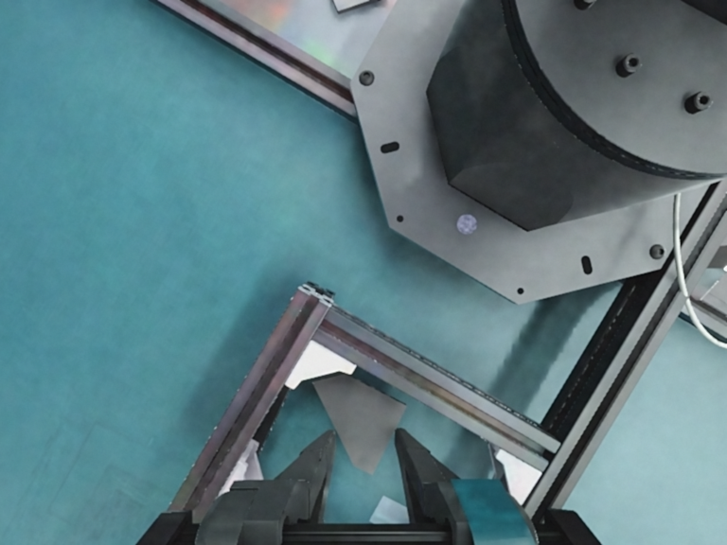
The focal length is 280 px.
From the lens, the plate @ 361,407 is about 17.4 centimeters away.
Pixel 654,269 is at a depth of 15.5 centimeters.
Of the pair pixel 57,0 and pixel 635,183, the one farther out is pixel 57,0.
Seen from the camera, pixel 191,326 lies at a depth of 19.1 centimeters.
